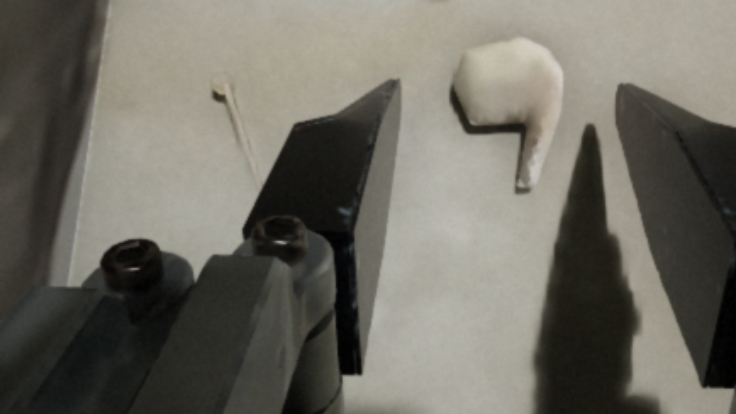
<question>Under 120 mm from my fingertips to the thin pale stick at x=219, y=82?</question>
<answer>yes</answer>
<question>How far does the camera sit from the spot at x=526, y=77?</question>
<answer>138 mm</answer>
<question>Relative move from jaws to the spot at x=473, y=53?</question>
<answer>left by 6 mm / up by 4 mm / forward by 10 mm</answer>
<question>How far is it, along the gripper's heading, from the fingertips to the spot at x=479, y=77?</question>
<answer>6 mm</answer>
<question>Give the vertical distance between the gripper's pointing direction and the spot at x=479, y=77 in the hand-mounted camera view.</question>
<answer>up by 1 mm</answer>
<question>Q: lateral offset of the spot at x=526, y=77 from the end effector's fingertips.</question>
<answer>right by 4 mm</answer>
